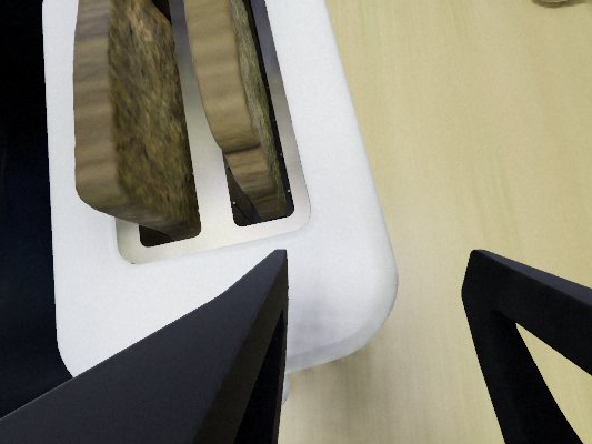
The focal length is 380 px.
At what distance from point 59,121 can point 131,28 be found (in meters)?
0.053

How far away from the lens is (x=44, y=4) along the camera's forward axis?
0.638ft

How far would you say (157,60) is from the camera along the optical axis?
18.3 centimetres

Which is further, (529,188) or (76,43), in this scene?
(529,188)

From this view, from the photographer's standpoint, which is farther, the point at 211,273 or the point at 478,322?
the point at 211,273

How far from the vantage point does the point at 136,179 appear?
0.138 metres

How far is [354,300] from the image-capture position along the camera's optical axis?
147mm

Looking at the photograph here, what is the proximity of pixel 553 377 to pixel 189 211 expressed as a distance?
0.954 ft

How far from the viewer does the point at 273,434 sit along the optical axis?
7.1 centimetres

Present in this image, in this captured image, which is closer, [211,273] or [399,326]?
[211,273]

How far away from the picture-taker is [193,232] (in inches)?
7.28

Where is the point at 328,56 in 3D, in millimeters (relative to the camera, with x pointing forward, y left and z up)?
(175, -15, 76)

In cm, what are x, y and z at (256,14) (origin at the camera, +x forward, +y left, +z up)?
(18.6, 1.9, 10.0)

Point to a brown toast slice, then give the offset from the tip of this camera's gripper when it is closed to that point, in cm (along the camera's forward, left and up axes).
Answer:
(216, 47), offset (2.6, 4.4, 6.6)

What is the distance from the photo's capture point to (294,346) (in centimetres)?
14.5

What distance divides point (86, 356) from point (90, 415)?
14.0 cm

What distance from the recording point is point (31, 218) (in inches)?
26.90

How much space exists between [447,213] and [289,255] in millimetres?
211
